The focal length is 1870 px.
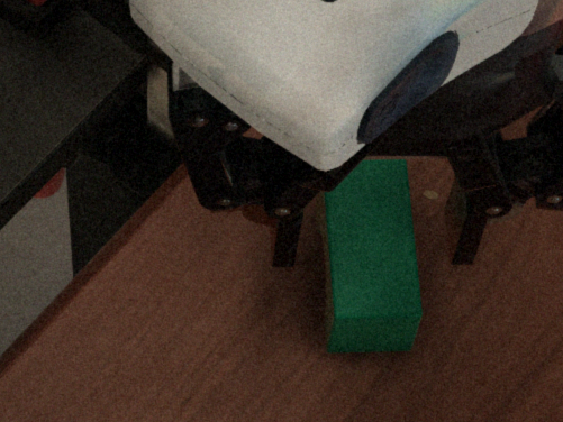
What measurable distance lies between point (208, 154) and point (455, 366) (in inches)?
5.35

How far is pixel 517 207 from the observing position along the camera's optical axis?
596mm

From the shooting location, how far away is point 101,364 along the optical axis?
623 millimetres

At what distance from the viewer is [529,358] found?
0.635 m

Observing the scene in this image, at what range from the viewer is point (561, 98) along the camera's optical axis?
1.791ft

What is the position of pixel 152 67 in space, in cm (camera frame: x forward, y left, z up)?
(68.8, 4.7, 5.3)

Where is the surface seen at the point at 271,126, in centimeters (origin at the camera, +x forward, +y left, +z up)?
(42.1, 0.2, 1.9)

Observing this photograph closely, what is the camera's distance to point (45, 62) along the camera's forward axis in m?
0.690

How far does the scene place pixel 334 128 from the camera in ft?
1.351

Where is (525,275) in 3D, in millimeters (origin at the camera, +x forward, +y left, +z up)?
(651, -85, -23)

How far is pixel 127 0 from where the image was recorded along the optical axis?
2.139ft

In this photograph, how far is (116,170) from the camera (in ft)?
2.468

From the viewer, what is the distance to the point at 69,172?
3.566ft
